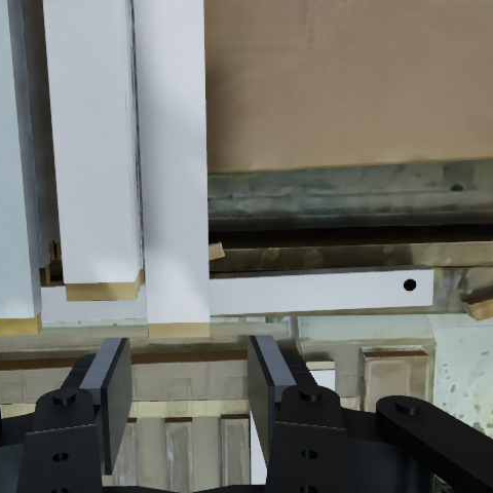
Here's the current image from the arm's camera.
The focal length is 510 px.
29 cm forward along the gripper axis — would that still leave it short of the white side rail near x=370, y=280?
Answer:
no
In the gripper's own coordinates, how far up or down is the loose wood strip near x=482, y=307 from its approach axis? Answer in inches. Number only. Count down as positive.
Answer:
1.3
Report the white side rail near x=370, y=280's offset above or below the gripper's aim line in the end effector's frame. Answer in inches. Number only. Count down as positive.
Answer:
0.5
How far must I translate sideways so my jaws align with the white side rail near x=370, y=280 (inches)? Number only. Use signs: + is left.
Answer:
-4.3
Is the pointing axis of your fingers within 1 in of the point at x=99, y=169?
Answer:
no
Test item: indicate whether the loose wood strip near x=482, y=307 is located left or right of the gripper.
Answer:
right
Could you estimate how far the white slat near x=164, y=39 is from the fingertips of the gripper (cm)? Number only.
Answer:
10.6
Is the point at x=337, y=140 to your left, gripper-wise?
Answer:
no
